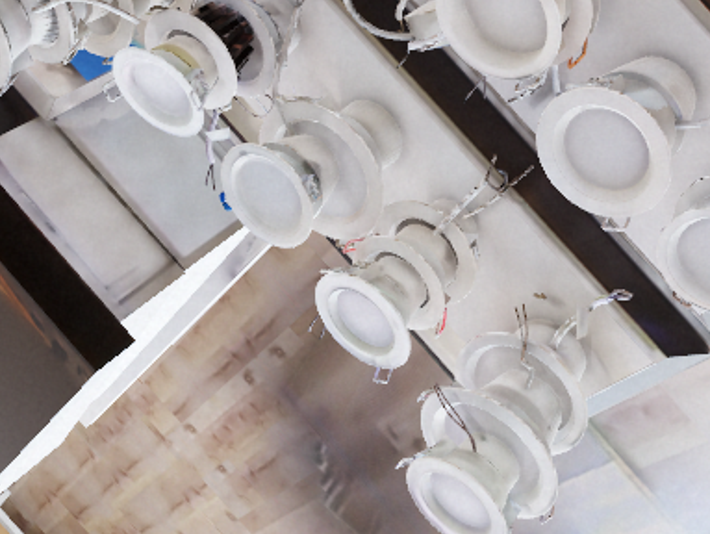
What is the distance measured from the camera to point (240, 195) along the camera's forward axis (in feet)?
2.624

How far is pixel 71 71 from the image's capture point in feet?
3.259

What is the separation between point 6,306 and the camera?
902 millimetres

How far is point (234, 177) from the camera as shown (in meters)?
0.790

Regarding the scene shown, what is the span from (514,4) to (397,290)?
27.1 cm

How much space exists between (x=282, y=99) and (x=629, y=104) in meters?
0.320

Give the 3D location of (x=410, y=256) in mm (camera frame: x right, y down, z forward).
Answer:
(46, -9, 775)

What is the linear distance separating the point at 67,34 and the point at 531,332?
0.451 meters

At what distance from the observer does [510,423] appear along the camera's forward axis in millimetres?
749

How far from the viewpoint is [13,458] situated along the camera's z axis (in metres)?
1.103

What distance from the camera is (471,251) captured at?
0.793 metres

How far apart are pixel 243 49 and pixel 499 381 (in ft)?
1.148

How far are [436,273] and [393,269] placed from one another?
0.037 metres

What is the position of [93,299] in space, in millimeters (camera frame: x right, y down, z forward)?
(-232, 27, 886)

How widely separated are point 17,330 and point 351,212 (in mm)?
334

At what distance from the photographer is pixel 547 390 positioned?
31.76 inches

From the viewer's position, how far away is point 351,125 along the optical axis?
791mm

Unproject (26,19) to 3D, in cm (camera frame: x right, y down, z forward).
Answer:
(-23.7, -18.0, 70.5)
